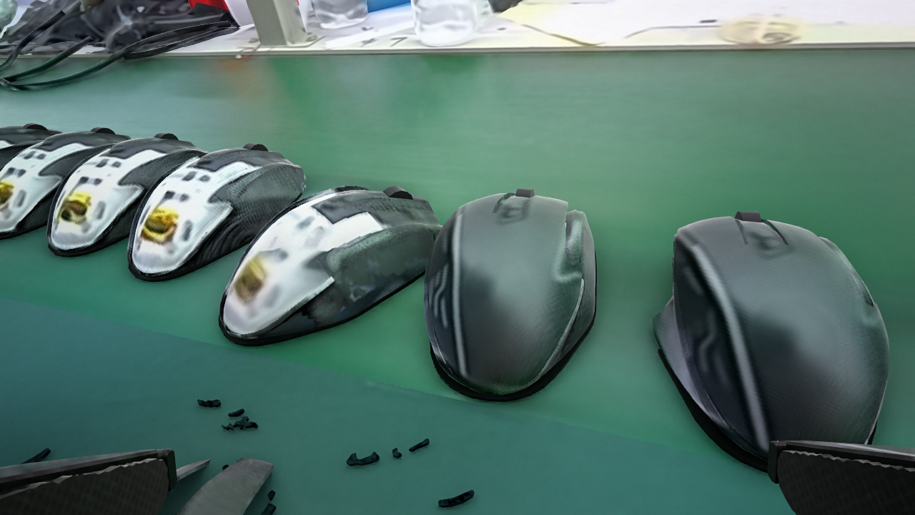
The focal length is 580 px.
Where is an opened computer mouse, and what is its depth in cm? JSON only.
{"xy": [328, 241], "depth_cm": 26.3}
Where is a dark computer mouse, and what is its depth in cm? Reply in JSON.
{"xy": [759, 292], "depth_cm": 19.4}
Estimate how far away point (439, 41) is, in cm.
57.3
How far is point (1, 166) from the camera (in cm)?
42.2
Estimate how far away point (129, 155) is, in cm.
36.9
